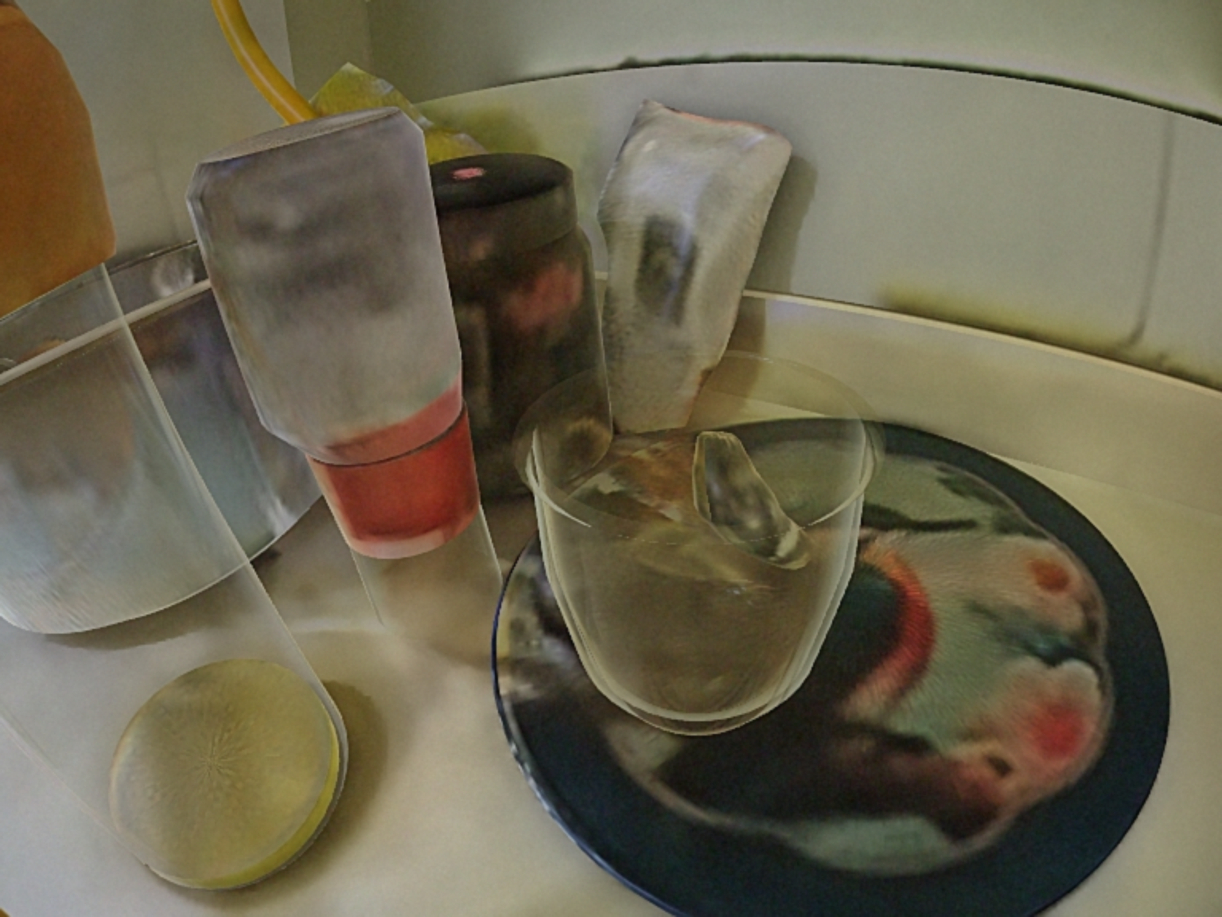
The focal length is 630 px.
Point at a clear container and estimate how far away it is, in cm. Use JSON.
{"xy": [716, 451], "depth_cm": 16.0}
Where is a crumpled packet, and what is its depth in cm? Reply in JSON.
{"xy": [672, 290], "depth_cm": 25.0}
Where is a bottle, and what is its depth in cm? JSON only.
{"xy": [357, 347], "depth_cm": 12.9}
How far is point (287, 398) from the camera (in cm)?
13.1
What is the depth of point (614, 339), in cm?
26.6
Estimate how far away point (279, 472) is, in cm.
19.7
